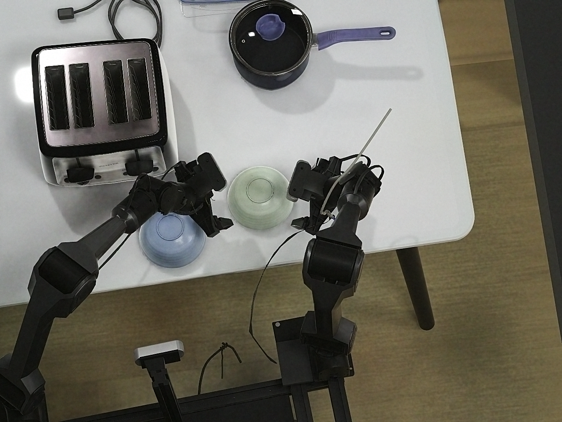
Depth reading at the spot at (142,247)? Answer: around 10.9 ft
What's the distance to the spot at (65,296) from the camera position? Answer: around 9.6 ft
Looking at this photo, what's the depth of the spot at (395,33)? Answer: around 11.1 ft
